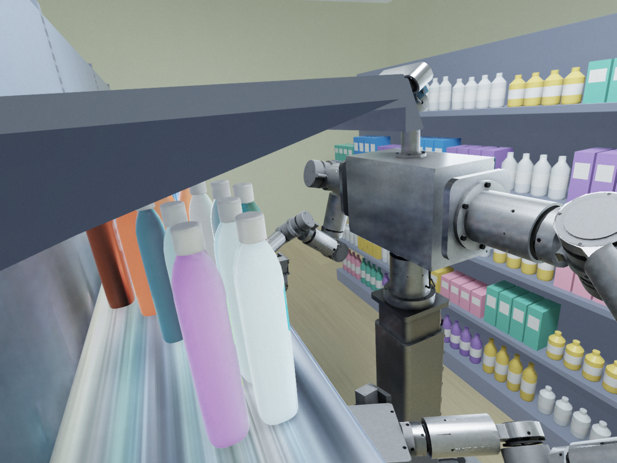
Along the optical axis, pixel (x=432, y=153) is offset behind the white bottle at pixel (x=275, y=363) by 52.2 centimetres.
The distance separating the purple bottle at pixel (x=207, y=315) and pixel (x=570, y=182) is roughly 160.9 centimetres.
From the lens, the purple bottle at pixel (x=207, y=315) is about 28.4 centimetres away.
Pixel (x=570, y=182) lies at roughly 139.9 centimetres from the camera.
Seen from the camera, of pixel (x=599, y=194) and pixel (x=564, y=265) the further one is pixel (x=564, y=265).
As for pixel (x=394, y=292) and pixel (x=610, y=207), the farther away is pixel (x=394, y=292).
